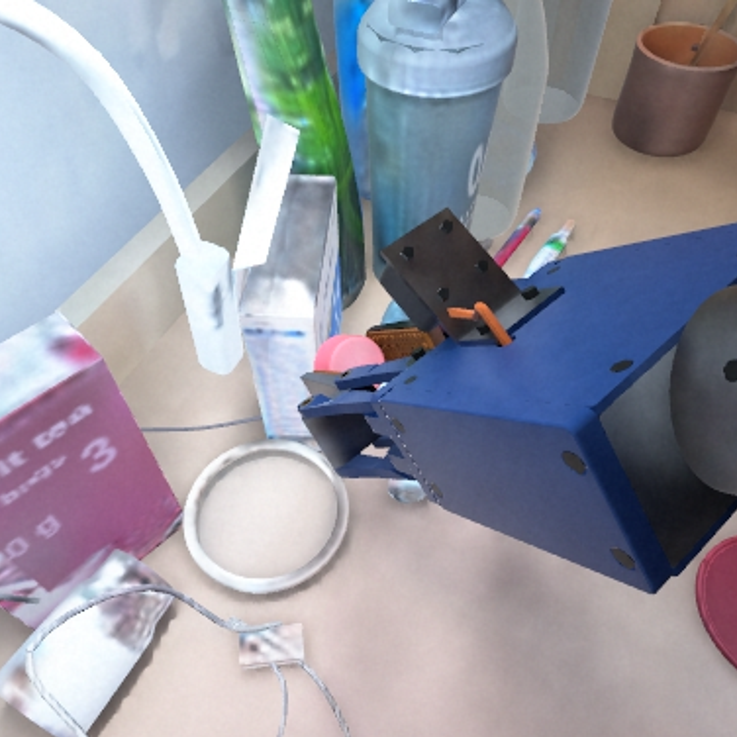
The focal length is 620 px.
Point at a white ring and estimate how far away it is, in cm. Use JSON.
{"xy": [269, 508], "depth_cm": 39.2}
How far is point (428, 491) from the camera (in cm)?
18.5
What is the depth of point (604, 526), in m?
0.117
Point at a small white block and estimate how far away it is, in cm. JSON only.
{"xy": [275, 647], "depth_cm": 33.1}
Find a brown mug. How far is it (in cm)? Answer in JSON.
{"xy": [663, 100], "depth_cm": 57.5}
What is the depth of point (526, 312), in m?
0.166
